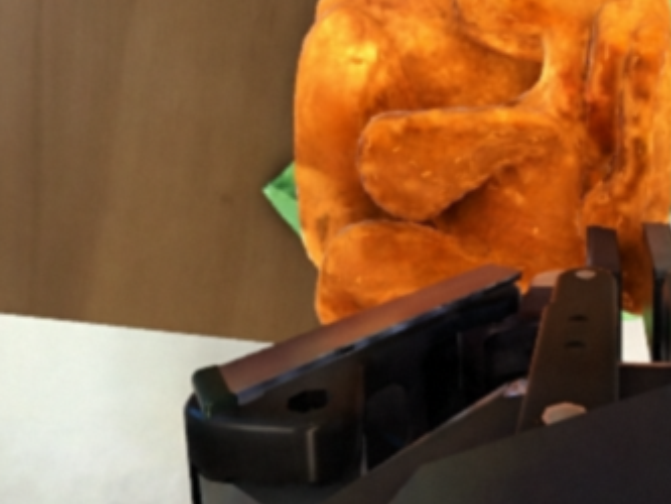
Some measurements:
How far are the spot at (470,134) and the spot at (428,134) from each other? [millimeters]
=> 10 mm.
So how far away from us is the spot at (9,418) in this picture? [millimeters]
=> 1331 mm.
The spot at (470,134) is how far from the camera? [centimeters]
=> 17.1 cm.
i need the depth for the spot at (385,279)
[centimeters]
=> 19.0 cm.
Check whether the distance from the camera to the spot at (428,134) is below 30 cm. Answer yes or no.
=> Yes.
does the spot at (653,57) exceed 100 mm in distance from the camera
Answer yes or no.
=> Yes.
